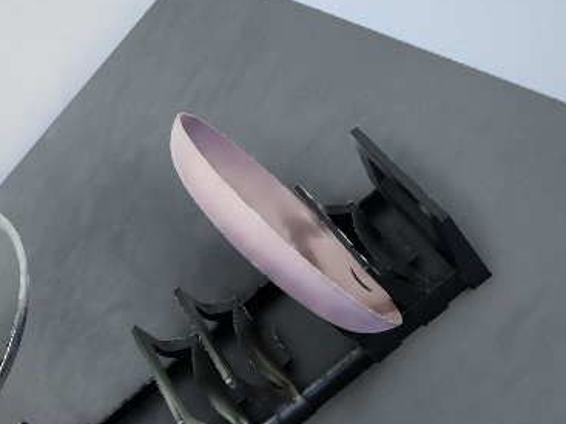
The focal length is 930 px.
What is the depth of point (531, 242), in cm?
61.8
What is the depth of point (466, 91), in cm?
71.6
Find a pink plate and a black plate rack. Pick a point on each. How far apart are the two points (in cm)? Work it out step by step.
Pink plate: at (264, 218), depth ≈ 68.3 cm
Black plate rack: at (275, 347), depth ≈ 68.2 cm
Difference in the image plane ≈ 9.5 cm
Depth difference = 68.3 - 68.2 = 0.1 cm
Distance = √(difference in the image plane² + depth difference²) = √(9.5² + 0.1²) = 9.5 cm
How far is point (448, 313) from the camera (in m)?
0.63
